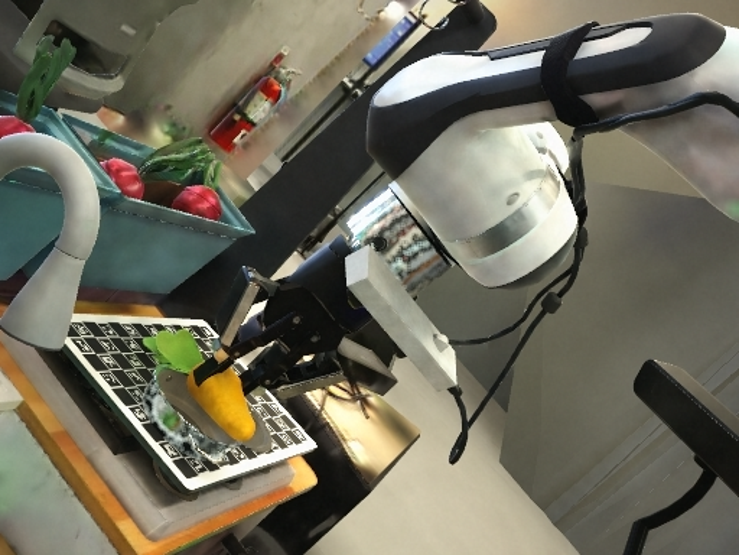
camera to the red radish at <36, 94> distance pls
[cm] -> 64.5 centimeters
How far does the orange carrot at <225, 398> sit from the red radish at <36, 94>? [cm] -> 27.2 centimeters
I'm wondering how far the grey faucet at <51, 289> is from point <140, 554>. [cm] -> 26.1 centimeters
